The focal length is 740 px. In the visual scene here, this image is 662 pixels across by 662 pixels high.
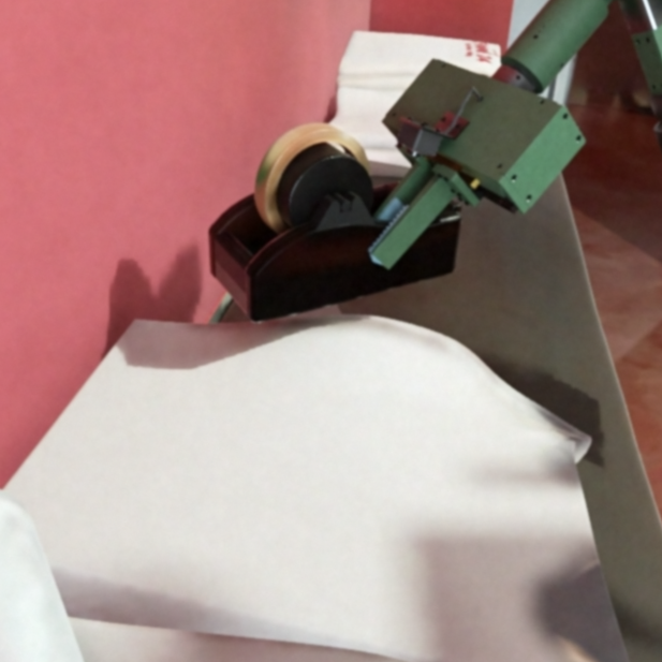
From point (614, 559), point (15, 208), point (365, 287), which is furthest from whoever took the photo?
point (614, 559)

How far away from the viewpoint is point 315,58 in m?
1.323

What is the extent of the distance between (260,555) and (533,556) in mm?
158

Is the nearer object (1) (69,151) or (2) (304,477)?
(2) (304,477)

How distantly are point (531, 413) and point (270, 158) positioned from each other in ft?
0.921

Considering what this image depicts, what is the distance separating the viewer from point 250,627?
1.322 ft

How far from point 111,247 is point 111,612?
11.83 inches

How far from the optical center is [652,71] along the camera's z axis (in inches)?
21.71

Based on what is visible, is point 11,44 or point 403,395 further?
point 403,395

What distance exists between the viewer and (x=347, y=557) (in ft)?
1.424

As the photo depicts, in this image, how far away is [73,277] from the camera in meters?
0.559

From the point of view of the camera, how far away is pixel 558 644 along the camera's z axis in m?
0.383

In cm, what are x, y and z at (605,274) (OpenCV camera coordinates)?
(87.7, -18.2, 232.4)

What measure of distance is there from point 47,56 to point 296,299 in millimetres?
235

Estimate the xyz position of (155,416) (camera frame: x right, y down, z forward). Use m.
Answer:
(-0.125, 0.061, 0.537)

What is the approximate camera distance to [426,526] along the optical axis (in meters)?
0.454

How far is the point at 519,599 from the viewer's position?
0.407 meters
